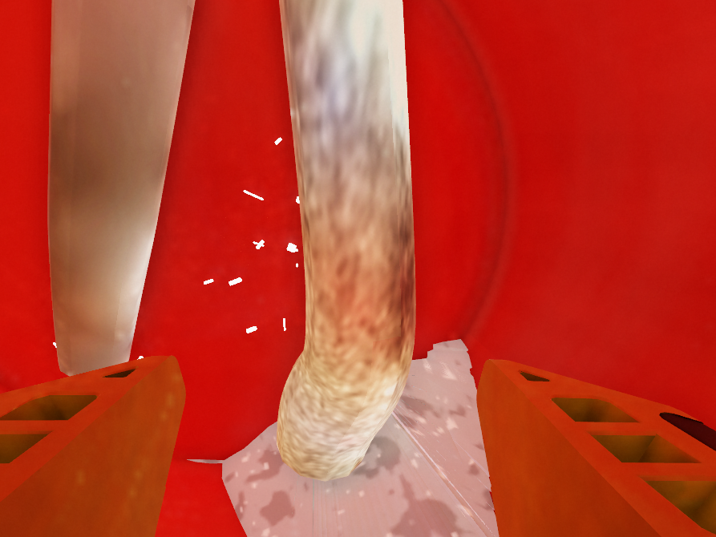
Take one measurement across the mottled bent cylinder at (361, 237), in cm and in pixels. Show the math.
Actual size: about 3.6 cm
Opposite edges: (302, 237), (413, 237)
Size in the image = 413 - 302 = 111 px
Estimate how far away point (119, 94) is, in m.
0.097
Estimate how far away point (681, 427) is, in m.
0.062
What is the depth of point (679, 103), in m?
0.090
